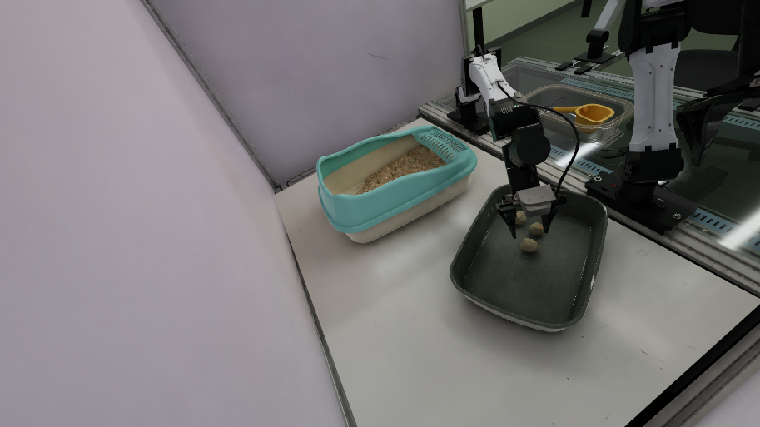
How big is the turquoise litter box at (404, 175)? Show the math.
Physical size ≈ 45.4 cm
Endpoints: (323, 208), (470, 149)
Size in the image = √((470 − 323)² + (208 − 149)²) = 158 px
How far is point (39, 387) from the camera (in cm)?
15.5
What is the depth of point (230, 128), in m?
1.072
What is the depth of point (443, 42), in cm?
129.0
